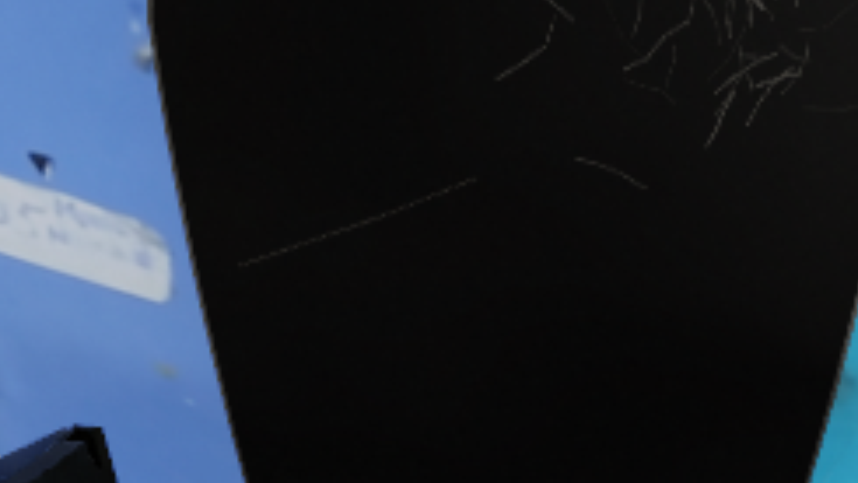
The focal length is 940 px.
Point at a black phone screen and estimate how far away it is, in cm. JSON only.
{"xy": [506, 358], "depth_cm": 9.9}
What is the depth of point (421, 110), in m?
0.085
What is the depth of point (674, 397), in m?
0.101
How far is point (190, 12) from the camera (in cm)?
8.2
